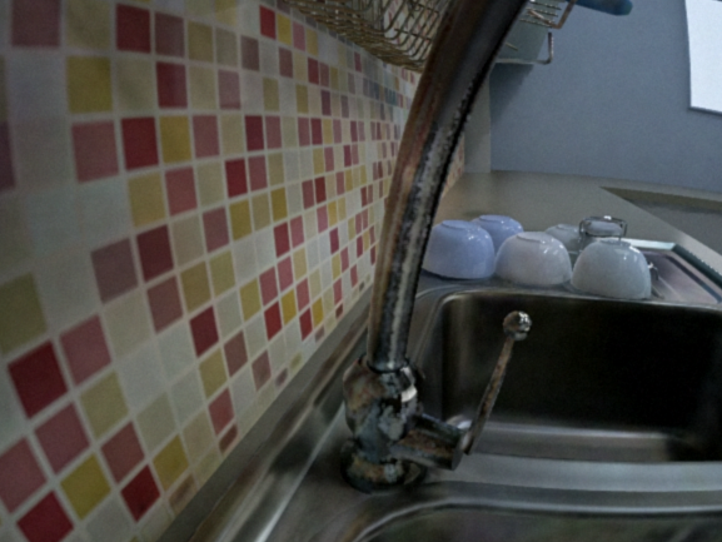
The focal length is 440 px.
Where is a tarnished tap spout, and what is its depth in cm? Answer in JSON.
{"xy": [439, 125], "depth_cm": 12.2}
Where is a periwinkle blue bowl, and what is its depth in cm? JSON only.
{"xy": [464, 245], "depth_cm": 54.5}
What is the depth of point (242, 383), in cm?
26.0
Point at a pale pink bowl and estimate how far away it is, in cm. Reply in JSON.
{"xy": [522, 253], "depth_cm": 53.7}
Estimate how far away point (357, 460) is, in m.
0.23
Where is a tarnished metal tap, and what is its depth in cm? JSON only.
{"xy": [378, 407], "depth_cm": 20.4}
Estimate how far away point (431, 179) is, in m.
0.14
